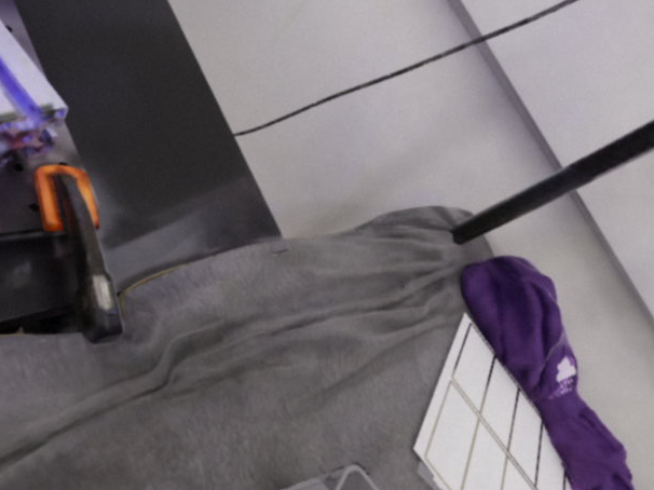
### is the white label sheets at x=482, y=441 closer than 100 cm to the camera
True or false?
true

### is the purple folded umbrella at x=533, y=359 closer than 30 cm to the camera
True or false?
false

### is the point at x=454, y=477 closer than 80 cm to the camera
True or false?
true

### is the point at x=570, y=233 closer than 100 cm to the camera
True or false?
true

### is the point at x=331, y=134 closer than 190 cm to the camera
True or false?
true

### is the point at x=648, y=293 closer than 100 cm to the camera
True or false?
true

